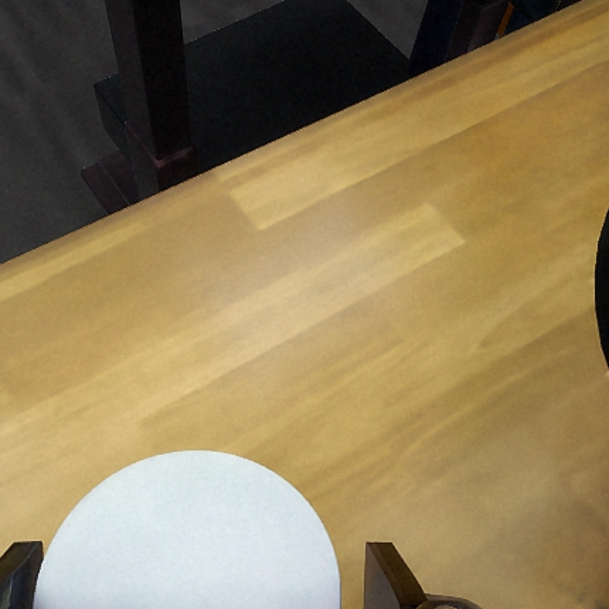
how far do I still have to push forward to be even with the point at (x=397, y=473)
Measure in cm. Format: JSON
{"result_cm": 6.5}

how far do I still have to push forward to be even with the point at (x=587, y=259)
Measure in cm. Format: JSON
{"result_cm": 11.8}

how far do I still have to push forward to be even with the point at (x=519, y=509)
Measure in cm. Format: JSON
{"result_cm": 5.8}

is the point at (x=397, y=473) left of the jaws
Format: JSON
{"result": false}

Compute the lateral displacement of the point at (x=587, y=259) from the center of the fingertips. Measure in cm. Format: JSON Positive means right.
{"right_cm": 16.5}

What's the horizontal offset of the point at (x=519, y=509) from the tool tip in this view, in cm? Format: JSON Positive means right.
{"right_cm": 11.5}

